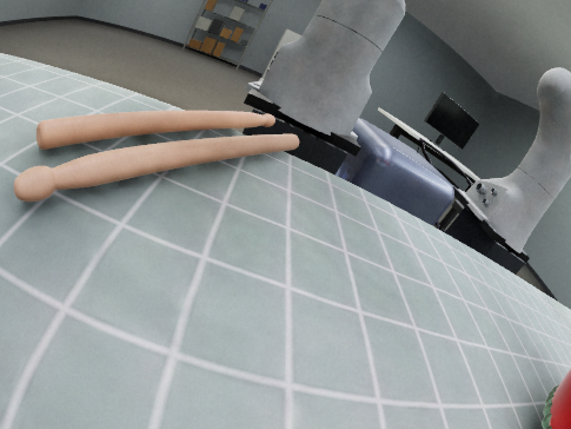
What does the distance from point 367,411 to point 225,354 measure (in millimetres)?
56

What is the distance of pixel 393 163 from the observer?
0.45 m

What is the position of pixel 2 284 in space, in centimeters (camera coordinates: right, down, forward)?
(-9.3, 2.1, 6.5)

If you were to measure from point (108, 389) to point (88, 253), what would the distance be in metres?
0.05

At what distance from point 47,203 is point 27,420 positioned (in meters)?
0.09

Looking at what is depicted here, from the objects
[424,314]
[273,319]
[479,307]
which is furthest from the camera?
[479,307]

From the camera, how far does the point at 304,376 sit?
0.305 ft

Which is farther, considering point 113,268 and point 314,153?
point 314,153

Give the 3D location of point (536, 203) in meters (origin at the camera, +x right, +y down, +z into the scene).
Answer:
(0.501, -0.032, 0.451)

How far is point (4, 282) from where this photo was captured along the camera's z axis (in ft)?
0.22

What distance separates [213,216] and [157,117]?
8.3cm

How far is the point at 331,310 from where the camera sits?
0.13 m

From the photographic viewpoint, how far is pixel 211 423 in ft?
0.22

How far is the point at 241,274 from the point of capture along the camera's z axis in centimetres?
12.3

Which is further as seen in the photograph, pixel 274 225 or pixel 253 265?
pixel 274 225

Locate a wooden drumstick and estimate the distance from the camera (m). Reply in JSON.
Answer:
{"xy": [90, 173], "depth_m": 0.108}

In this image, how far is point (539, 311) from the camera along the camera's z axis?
296mm

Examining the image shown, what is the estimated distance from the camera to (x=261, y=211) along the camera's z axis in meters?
0.17
